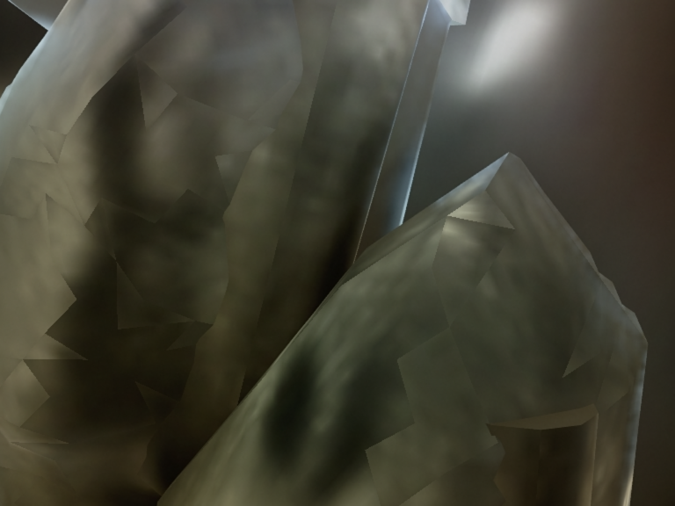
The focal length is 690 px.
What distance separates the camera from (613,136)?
0.353 feet

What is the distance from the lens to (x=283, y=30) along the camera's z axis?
62mm

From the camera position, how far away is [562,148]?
0.11 metres

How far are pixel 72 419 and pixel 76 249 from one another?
0.060 ft

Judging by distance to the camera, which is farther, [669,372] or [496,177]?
[669,372]

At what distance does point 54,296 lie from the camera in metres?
0.07

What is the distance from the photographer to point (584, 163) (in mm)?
109

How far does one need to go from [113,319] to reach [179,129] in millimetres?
21

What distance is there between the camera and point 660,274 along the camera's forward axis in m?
0.11

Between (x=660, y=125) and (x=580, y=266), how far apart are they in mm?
52

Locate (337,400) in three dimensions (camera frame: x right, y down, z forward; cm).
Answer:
(0.0, 1.2, 5.7)

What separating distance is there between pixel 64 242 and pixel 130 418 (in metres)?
0.02

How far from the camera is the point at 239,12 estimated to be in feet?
0.20

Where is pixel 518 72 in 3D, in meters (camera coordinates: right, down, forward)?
(0.029, -0.029, 0.107)

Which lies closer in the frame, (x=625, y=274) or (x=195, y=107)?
(x=195, y=107)

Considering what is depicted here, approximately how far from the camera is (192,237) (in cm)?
6.9

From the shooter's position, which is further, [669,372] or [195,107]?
[669,372]

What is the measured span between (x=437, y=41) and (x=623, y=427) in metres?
0.04

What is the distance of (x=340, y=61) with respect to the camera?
0.06 meters

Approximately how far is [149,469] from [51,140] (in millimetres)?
38

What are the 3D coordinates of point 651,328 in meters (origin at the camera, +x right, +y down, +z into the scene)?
(0.054, 0.013, 0.114)
